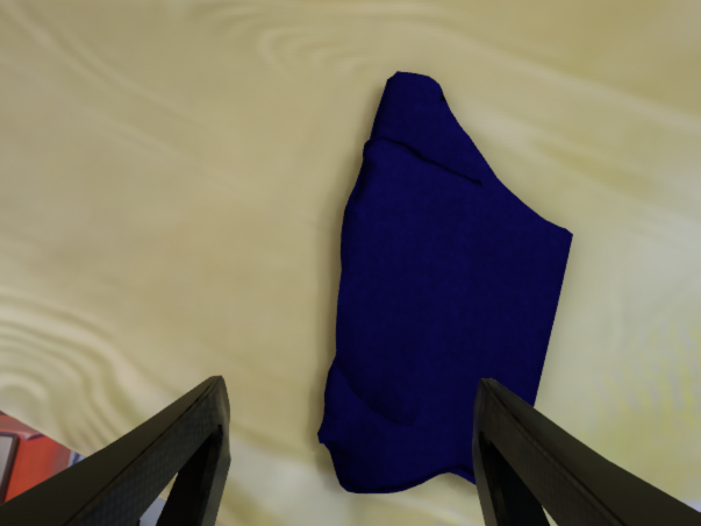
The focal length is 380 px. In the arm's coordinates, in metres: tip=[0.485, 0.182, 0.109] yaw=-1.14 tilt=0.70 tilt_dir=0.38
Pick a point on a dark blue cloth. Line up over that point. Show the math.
Dark blue cloth: at (473, 300)
Going straight down, the gripper lands at: (342, 387)
Offset right in the image ≈ 0.050 m
Offset up in the image ≈ 0.033 m
Image right, in the arm's axes = (cos(yaw), sin(yaw)) = (cos(-1.14), sin(-1.14)) = (0.418, -0.909)
Image up, in the arm's axes = (-sin(yaw), cos(yaw)) = (0.909, 0.418)
Move = offset right × image right + offset up × image up = 0.050 × (0.418, -0.909) + 0.033 × (0.909, 0.418) = (0.051, -0.032) m
Target = tip + move = (0.485, 0.182) + (0.051, -0.032) = (0.536, 0.150) m
Distance to move = √(0.051² + (-0.032)²) = 0.060 m
Lined up before moving (within 0.02 m)? 0.060 ≥ 0.02, so no
